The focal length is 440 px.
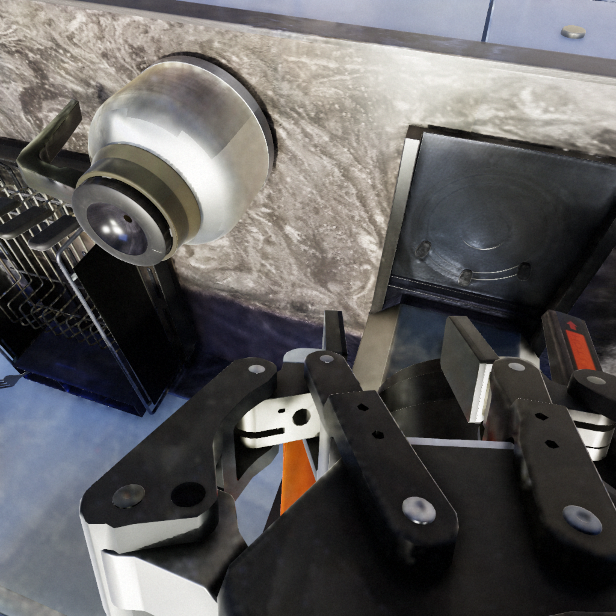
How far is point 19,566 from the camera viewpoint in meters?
0.68

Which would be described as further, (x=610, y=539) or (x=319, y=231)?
(x=319, y=231)

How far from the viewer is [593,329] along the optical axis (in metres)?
0.54

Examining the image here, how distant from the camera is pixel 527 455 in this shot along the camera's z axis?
8.2 centimetres

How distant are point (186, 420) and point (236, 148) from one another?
1.192ft

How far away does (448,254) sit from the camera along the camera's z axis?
0.51m

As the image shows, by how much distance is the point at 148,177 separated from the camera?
0.37 metres

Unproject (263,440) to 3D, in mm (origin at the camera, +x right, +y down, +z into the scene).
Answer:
(-12, 35, 118)

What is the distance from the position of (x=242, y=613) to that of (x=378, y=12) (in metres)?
0.52

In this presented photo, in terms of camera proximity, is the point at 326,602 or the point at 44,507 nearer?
the point at 326,602

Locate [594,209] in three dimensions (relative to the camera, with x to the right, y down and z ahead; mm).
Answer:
(266, -92, 413)

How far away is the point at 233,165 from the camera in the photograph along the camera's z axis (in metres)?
0.41

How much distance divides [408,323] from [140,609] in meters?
0.47

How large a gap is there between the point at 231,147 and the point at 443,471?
38.1cm

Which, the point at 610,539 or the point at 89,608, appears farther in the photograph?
the point at 89,608

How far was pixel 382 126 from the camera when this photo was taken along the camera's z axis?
43.5 cm

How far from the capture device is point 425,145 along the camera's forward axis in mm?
418
